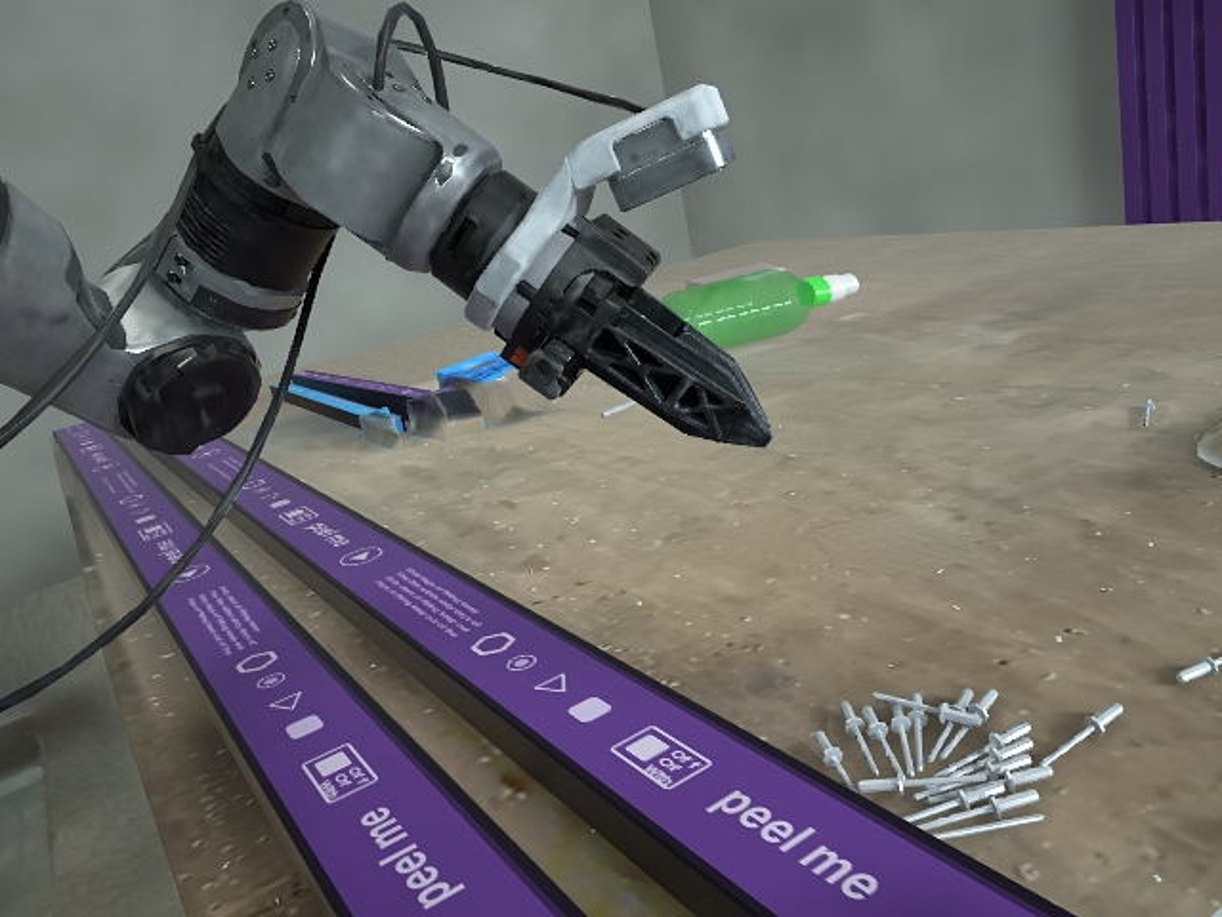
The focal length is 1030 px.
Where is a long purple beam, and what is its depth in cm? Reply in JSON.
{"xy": [690, 830], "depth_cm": 30.7}
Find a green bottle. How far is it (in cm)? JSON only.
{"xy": [785, 302], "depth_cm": 99.9}
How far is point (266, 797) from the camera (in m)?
0.373
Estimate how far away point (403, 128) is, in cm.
35.8
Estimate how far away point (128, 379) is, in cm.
42.2
